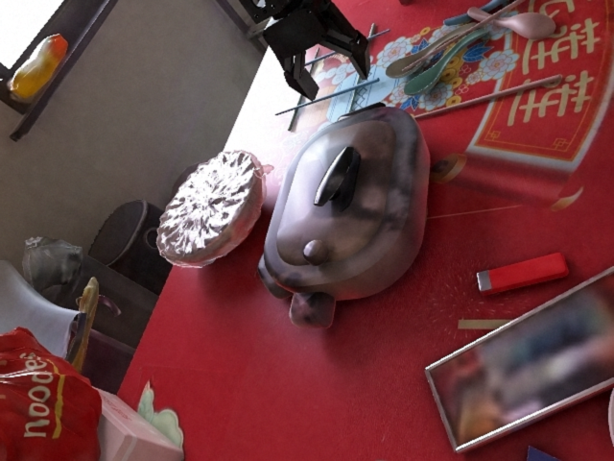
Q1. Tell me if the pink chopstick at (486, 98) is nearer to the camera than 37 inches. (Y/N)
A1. Y

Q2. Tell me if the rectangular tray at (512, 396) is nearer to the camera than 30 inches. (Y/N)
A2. Y

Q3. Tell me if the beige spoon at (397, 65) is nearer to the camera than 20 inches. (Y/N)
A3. N

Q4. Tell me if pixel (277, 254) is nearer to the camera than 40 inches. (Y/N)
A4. Y

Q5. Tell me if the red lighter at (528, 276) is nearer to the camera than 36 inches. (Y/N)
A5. Y

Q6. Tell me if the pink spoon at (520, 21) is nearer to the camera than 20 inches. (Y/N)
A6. N

